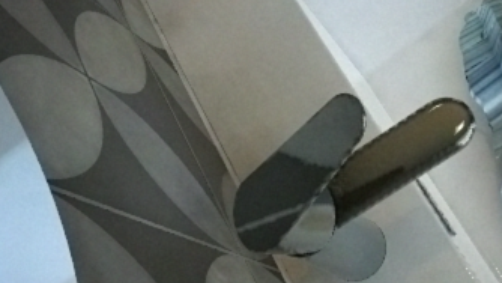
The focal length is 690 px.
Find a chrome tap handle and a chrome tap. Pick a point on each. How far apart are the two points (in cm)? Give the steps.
Chrome tap handle: pixel (286, 217), depth ≈ 37.3 cm
Chrome tap: pixel (424, 127), depth ≈ 40.8 cm
Offset across the image ≈ 9.7 cm
Depth offset = 40.8 - 37.3 = 3.5 cm
Straight-line distance = √(offset across the image² + depth offset²) = √(9.7² + 3.5²) = 10.3 cm
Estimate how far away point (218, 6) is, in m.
0.623
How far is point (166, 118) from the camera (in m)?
0.512
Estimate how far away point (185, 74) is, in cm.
61.9
